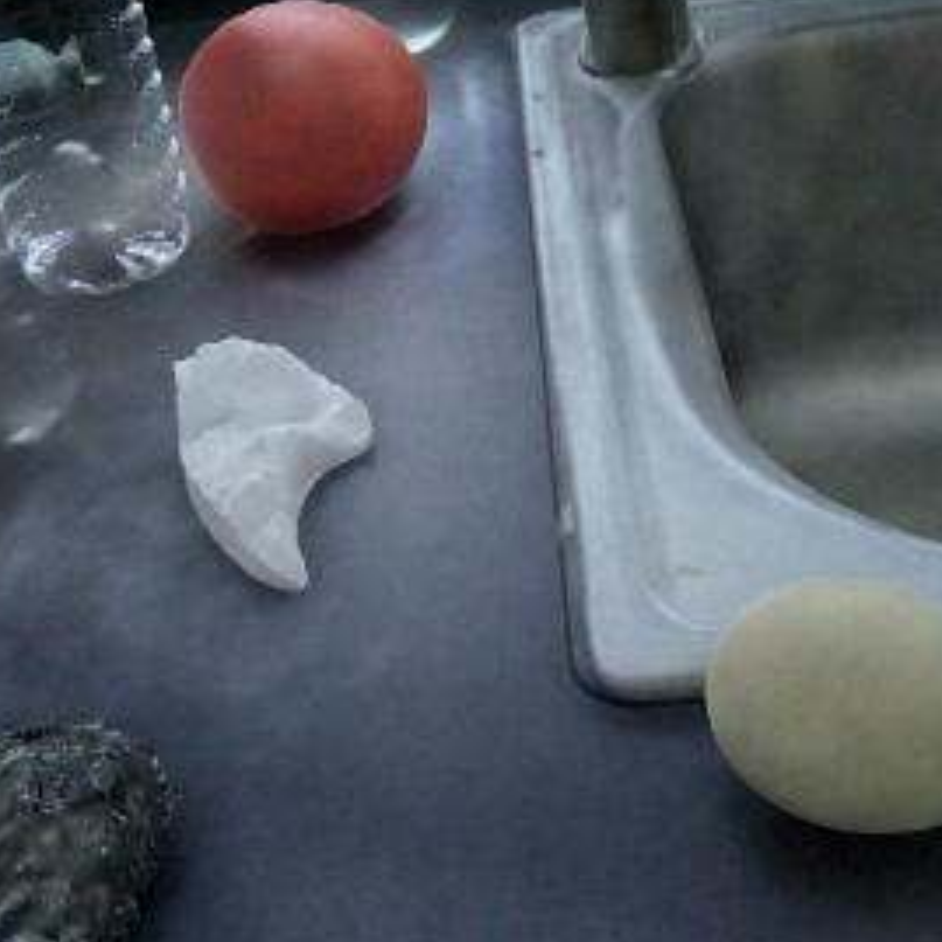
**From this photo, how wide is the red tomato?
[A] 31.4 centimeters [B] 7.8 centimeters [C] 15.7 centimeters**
[B]

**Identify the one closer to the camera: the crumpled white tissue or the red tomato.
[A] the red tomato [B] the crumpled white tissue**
[B]

